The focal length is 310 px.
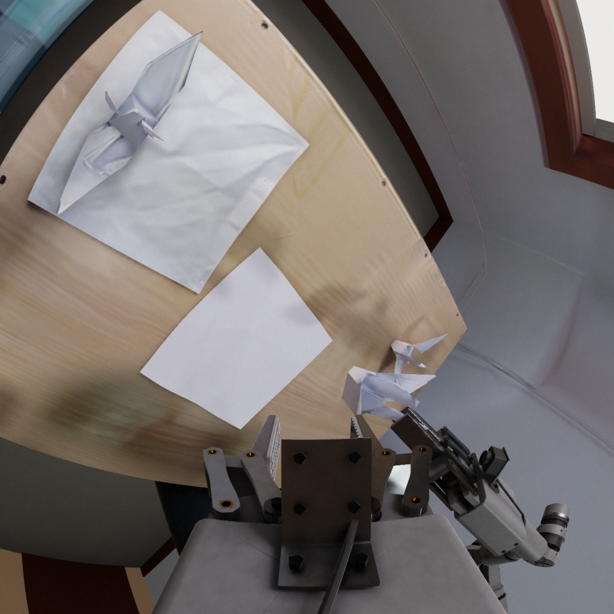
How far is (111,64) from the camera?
0.177 meters

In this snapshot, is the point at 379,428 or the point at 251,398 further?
the point at 379,428

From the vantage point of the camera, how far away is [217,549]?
0.074 meters

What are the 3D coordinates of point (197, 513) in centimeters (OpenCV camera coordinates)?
(-21.2, 40.1, 48.5)

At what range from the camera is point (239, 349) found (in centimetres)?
39.5

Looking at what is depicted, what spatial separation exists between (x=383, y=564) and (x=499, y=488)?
0.313m

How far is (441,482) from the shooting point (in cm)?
26.5

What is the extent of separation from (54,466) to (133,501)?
52.5cm

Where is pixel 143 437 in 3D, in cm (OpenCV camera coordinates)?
(-23.3, 18.5, 37.4)

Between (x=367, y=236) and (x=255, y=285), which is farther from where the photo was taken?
(x=367, y=236)

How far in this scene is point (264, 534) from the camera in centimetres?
8.3

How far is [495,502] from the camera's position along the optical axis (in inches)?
9.07

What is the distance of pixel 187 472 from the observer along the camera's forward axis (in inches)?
17.76

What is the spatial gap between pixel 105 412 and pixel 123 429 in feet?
0.129

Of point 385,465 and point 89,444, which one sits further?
point 89,444

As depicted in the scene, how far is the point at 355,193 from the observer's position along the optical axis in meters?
0.383

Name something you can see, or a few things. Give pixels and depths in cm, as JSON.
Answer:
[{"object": "origami crane", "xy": [380, 388], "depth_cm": 28.5}, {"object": "white paper square", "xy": [220, 332], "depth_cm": 36.9}]

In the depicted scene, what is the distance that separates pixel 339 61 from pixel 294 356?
42.66 inches
